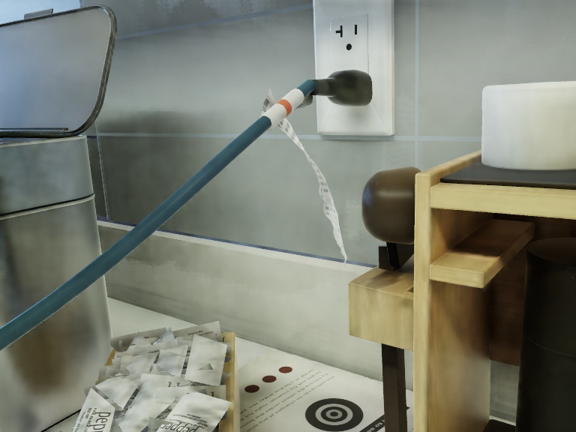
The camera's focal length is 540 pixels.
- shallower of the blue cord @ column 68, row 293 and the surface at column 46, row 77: blue cord @ column 68, row 293
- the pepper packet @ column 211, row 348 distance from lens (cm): 36.2
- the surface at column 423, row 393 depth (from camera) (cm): 27.6
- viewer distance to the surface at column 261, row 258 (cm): 50.9
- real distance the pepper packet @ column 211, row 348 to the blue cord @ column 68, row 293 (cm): 13.5
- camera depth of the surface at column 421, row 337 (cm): 27.0
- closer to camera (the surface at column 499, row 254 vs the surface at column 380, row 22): surface at column 499, row 254
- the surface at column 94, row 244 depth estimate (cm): 43.1
